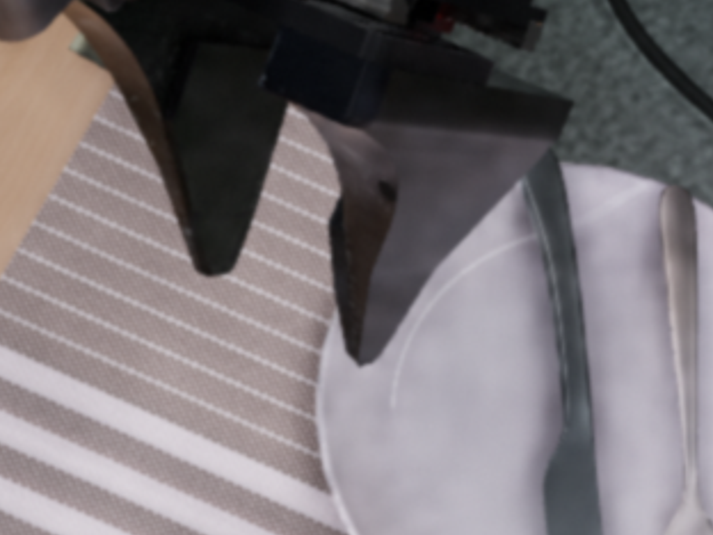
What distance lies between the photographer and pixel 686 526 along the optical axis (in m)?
0.485

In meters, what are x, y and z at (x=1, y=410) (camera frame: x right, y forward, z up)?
(-0.136, 0.494, -0.054)

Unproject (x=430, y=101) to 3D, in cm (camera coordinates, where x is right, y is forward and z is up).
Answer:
(1.4, 24.6, 3.1)

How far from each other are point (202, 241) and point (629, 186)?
0.240 m

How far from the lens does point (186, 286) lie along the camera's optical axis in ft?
1.690

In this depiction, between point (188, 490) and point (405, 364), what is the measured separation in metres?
0.097

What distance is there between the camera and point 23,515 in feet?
1.579

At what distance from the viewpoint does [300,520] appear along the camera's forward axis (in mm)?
489

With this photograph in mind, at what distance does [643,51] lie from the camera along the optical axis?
1.246 m

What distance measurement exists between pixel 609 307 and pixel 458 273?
0.062m

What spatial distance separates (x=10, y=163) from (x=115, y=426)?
0.118 meters

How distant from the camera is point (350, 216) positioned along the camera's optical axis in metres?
0.287

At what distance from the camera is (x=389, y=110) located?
9.17 inches

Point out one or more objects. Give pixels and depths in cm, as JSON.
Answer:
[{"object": "table knife", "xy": [542, 202], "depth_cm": 51.0}]

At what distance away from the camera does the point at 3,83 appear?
1.771 feet
